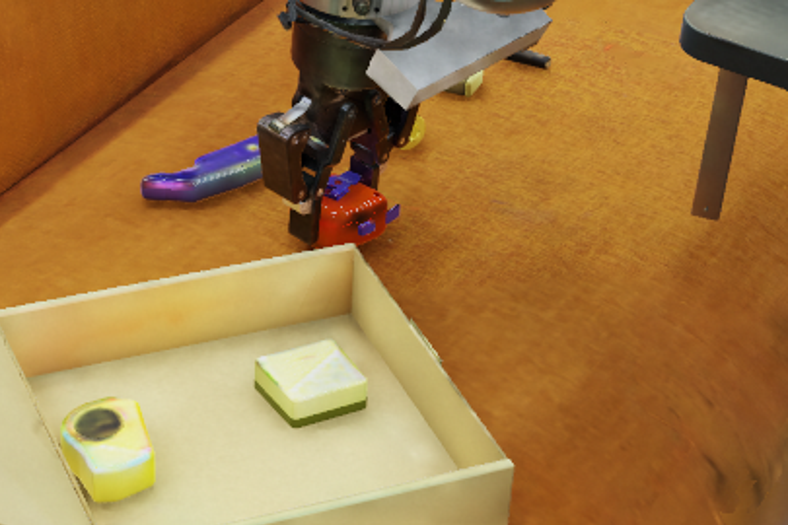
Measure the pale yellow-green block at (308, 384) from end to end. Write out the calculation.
Physical size ~ 6.1 cm
Endpoints: (262, 397), (359, 371)
Size in the image = sqrt((359 - 262)**2 + (397 - 371)**2) = 100 px
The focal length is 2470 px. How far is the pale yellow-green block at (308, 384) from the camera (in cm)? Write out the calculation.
Depth = focal length * physical size / size in the image = 2470 * 6.1 / 100 = 150.7 cm
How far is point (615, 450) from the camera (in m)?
1.51
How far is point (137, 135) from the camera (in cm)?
180.0
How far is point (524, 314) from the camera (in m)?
1.60
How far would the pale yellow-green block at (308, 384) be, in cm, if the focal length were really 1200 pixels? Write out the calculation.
Depth = focal length * physical size / size in the image = 1200 * 6.1 / 100 = 73.2 cm
